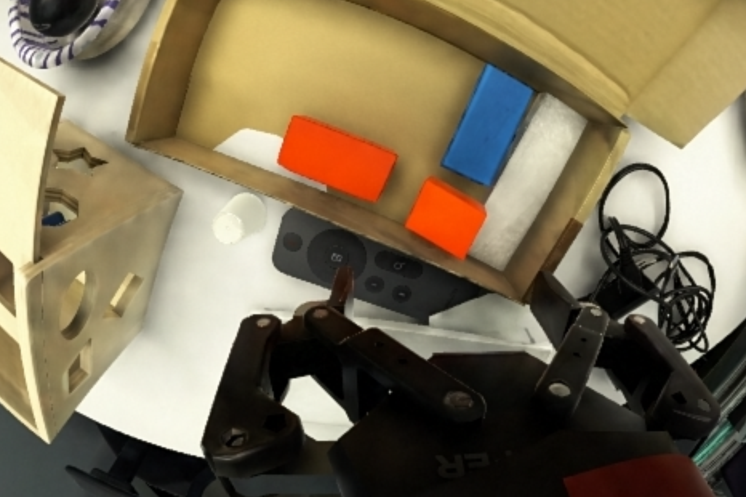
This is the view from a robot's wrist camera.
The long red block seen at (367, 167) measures 3 cm across.
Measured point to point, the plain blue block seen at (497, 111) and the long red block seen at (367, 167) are 7 cm apart.
